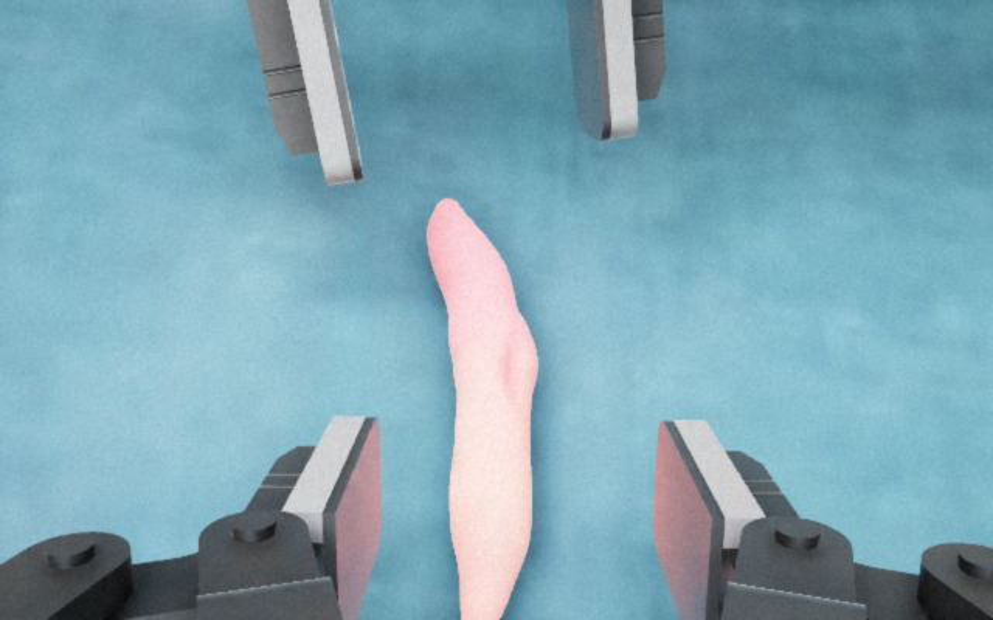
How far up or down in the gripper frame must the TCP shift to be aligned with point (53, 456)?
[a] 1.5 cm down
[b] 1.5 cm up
[a] 1.5 cm down

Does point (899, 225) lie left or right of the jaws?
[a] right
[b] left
[a] right

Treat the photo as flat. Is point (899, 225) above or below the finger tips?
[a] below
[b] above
[b] above

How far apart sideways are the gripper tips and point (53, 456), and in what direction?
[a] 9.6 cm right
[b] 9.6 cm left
[b] 9.6 cm left

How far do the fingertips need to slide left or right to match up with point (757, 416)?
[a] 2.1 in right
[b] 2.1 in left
[a] 2.1 in right

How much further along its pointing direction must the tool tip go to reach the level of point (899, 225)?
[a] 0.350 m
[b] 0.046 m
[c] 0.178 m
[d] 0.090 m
[d] 0.090 m

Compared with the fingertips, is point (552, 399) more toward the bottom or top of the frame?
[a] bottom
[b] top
[b] top

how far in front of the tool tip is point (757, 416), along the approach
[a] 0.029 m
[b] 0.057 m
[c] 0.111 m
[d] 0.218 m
[b] 0.057 m

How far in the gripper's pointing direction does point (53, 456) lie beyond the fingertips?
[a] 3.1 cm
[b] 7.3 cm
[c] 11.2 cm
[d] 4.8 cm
[d] 4.8 cm

